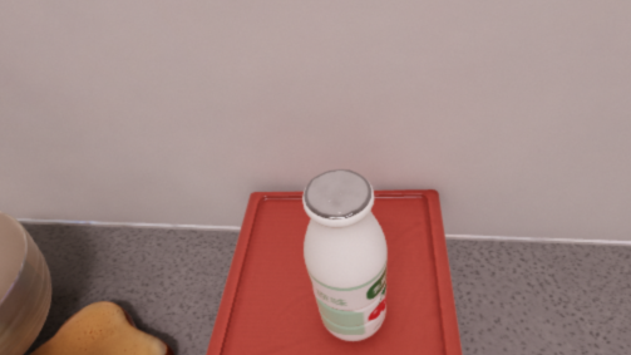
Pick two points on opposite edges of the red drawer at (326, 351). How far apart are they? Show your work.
Physical span: about 19.1 cm
Endpoints: (206, 351), (461, 351)
Span in the image = 461 - 206 = 255 px
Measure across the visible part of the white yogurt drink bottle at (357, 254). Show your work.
Physical span: about 4.9 cm
Endpoints: (303, 256), (387, 254)
Span in the image = sqrt((387 - 303)^2 + (256 - 254)^2) = 84 px
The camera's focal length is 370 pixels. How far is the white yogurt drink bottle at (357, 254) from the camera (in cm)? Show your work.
Distance from the camera = focal length * physical span / span in the image = 370 * 4.9 / 84 = 21.6 cm
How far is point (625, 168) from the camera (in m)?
0.343
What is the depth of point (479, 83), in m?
0.287
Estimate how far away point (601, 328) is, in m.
0.366
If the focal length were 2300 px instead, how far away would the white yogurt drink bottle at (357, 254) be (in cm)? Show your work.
Distance from the camera = focal length * physical span / span in the image = 2300 * 4.9 / 84 = 134.2 cm
